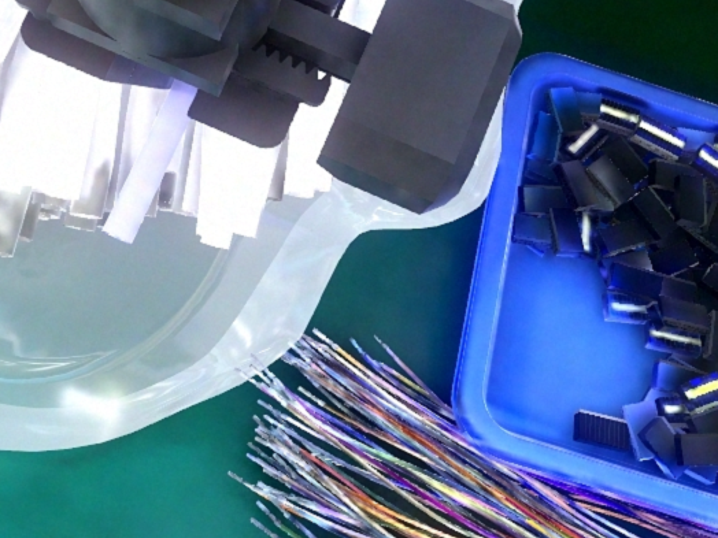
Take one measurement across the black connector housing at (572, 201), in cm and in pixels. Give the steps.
Real size ≈ 4.4 cm
Edges: (563, 162), (587, 261)
Size in the image = √((587 - 563)² + (261 - 162)²) = 102 px
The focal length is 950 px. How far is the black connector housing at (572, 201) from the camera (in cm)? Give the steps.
Depth = focal length × real size / size in the image = 950 × 4.4 / 102 = 41.0 cm
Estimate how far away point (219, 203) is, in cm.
35.2
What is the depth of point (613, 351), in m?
0.398
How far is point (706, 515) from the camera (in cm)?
34.8
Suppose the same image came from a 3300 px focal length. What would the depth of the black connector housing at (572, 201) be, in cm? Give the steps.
Depth = focal length × real size / size in the image = 3300 × 4.4 / 102 = 142.4 cm
